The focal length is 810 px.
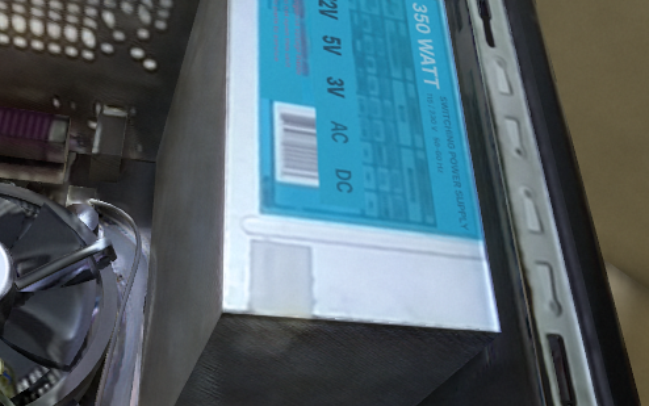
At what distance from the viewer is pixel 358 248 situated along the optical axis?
20.4 cm

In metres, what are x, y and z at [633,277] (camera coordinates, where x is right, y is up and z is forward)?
(0.175, -0.042, 0.452)

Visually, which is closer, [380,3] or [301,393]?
[301,393]

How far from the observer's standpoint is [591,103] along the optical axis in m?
0.390

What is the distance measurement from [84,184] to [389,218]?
7.46 inches

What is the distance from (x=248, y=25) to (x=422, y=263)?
0.278 ft

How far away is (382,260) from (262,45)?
0.237 feet

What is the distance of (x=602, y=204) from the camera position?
1.406ft

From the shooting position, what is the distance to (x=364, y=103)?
0.230 metres

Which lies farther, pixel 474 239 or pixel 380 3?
pixel 380 3

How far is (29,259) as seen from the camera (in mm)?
291

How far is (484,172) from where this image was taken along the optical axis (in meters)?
0.255

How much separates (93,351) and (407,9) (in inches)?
6.18

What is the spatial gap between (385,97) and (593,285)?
8.0 cm

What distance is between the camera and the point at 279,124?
21.7 cm

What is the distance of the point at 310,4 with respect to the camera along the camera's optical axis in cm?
24.5

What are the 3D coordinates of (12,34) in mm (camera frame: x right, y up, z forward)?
(-118, 64, 313)

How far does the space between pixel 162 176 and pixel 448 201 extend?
6.24 inches

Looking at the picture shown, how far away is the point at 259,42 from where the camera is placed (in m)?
0.230

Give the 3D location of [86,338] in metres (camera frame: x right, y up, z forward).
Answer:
(-0.083, -0.047, 0.294)
